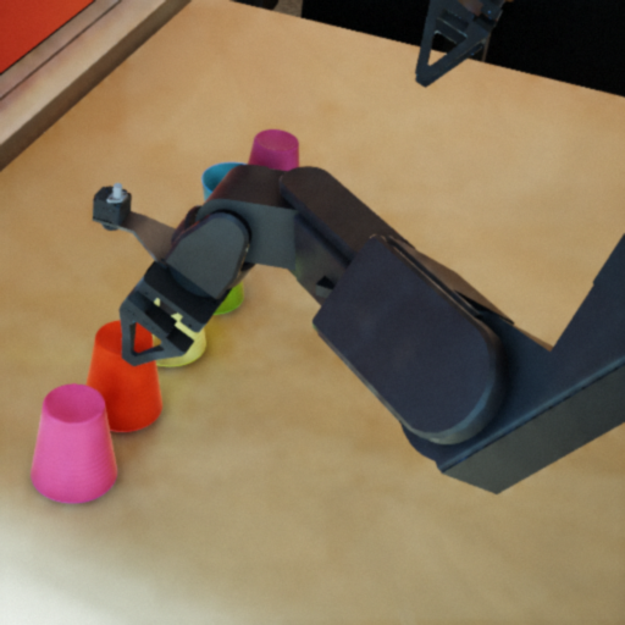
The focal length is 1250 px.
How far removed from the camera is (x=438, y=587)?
1059 mm

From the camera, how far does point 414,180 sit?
1.575 m

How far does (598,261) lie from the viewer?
147.7 cm

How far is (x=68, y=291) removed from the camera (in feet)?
4.327

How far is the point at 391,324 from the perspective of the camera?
2.684 ft

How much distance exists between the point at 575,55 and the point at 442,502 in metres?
1.451

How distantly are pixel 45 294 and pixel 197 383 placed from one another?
206mm

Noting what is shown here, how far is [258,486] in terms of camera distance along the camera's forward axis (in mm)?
1127

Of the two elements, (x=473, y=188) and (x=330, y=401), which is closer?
(x=330, y=401)

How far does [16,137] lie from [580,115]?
780 mm

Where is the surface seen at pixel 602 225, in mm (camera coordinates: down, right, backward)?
(-108, 358, -1542)

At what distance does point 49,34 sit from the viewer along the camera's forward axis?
5.254 ft

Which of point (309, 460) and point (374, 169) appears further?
point (374, 169)

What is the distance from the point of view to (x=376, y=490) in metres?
1.141

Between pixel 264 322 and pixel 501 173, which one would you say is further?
pixel 501 173

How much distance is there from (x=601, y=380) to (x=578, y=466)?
1.611ft

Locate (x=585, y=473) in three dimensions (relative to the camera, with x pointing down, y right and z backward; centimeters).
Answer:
(15.3, 26.0, -119.0)
